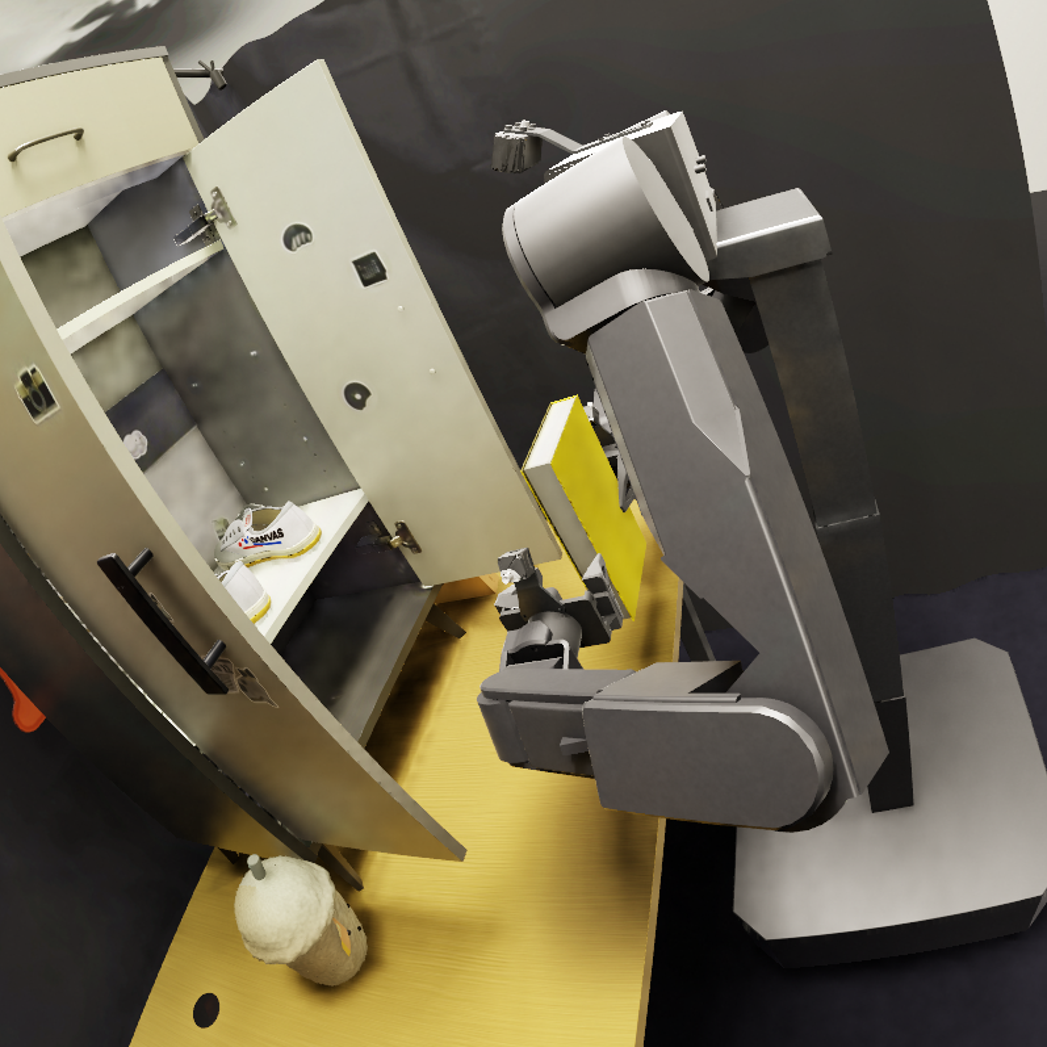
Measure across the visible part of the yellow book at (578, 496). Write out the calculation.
Actual span ≈ 28.1 cm
Edge pixels: (542, 419), (634, 616)
Span in the image = √((634 − 542)² + (616 − 419)²) = 217 px
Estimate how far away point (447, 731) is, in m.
0.974
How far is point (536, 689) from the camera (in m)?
0.512
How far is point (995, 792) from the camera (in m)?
1.017
